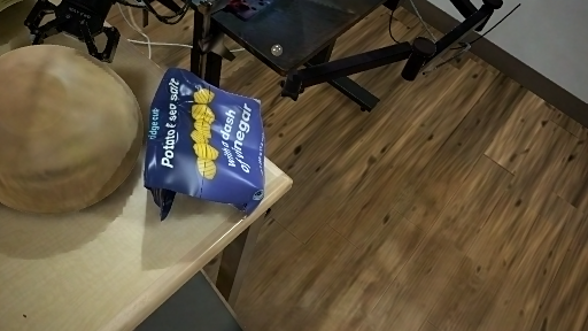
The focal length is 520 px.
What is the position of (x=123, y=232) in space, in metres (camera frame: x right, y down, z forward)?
(-0.270, 0.106, 0.826)

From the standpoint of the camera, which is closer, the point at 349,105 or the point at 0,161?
the point at 0,161

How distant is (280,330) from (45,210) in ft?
3.129

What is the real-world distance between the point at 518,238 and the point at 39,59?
5.773 feet

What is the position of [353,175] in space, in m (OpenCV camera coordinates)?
(0.223, 0.037, 1.962)

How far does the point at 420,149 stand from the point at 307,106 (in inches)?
19.34

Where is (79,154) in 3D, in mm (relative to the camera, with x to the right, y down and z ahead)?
(-308, -16, 748)

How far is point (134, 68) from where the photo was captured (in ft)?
3.340

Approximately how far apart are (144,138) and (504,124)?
1.809 m

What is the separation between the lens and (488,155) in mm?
2163

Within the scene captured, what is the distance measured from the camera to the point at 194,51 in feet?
4.439

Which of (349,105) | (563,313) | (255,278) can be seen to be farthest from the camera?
(349,105)

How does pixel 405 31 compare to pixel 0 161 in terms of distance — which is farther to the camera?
pixel 405 31

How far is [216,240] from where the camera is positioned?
0.851 metres

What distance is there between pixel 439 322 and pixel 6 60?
1461mm

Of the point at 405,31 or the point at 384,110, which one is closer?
the point at 384,110

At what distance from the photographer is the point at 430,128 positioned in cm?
218.0

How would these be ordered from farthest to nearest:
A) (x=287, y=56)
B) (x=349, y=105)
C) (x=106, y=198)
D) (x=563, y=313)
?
(x=349, y=105)
(x=563, y=313)
(x=287, y=56)
(x=106, y=198)

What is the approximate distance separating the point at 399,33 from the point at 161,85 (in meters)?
1.839

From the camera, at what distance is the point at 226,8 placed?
44.41 inches

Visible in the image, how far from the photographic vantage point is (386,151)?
2.061m

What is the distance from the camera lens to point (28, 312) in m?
0.732

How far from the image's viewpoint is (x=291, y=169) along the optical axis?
191.7cm
